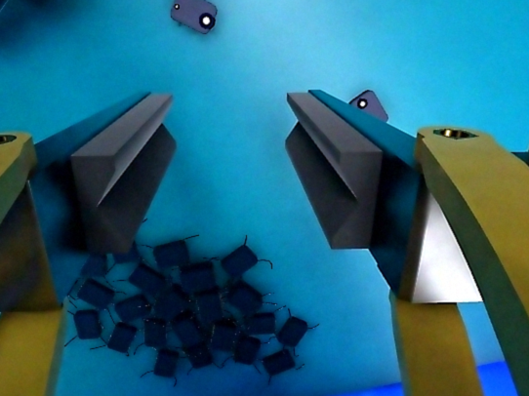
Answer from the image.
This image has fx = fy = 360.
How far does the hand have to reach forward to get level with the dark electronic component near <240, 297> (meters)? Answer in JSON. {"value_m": 0.034}
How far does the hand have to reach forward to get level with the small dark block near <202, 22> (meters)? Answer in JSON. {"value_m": 0.043}
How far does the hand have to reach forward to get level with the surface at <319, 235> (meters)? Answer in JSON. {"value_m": 0.044}
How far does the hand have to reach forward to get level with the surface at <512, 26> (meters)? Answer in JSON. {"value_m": 0.048}
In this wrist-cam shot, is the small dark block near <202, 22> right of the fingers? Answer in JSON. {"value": false}
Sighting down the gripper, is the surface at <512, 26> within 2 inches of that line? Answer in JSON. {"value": false}
